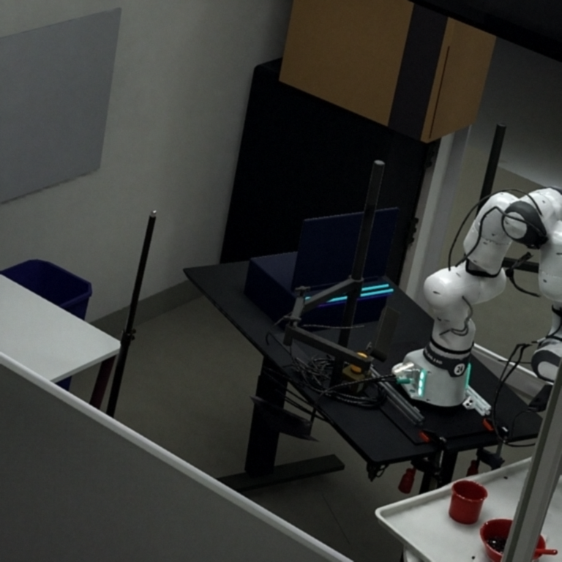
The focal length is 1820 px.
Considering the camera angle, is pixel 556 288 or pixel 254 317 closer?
pixel 556 288

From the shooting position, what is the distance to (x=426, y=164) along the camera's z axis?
6.53 meters

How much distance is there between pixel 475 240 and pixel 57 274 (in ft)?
5.95

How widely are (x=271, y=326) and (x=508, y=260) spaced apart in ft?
2.29

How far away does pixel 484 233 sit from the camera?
15.164 feet

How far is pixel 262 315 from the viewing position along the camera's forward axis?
5.23m

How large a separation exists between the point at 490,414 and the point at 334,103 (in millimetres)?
1733

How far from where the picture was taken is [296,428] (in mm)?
4854

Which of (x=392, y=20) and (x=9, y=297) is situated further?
(x=392, y=20)

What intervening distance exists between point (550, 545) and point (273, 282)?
1.14m

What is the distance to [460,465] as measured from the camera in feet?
20.33

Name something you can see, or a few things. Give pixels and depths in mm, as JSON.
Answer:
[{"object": "red mug", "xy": [467, 497], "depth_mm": 4634}]

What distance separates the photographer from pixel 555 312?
4.69 metres

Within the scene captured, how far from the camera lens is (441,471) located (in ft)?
16.13

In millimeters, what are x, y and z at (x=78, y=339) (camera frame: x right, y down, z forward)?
(-562, 161, 5059)

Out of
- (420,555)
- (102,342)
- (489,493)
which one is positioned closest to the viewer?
(420,555)

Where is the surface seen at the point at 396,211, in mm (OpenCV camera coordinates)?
(329, -197, 5197)

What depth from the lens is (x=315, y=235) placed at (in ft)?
16.61
